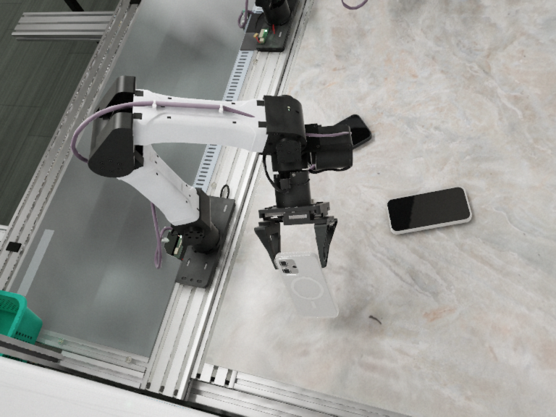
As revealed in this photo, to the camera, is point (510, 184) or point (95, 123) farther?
point (510, 184)

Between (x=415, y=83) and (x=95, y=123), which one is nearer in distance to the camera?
(x=95, y=123)

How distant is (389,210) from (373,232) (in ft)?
0.172

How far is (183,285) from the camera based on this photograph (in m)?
1.085

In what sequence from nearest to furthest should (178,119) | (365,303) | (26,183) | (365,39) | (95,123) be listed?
1. (178,119)
2. (95,123)
3. (365,303)
4. (365,39)
5. (26,183)

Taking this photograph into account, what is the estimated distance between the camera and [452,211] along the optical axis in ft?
3.267

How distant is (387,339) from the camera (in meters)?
0.934

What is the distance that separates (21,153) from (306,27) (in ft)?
5.700

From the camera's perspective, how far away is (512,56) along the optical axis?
1125 millimetres

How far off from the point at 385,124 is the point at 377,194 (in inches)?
6.58

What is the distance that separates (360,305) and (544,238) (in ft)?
1.140

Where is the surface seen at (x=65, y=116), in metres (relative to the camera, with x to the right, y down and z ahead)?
(-0.559, -0.241, 1.393)

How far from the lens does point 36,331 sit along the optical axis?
110.3cm

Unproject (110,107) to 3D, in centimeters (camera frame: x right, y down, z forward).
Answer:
(-22.2, -13.4, 70.2)

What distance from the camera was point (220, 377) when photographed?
3.254ft

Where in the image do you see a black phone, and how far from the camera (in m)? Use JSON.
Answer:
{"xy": [441, 203], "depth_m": 1.008}

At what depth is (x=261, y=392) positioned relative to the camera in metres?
0.961

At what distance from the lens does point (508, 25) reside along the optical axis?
3.810 ft
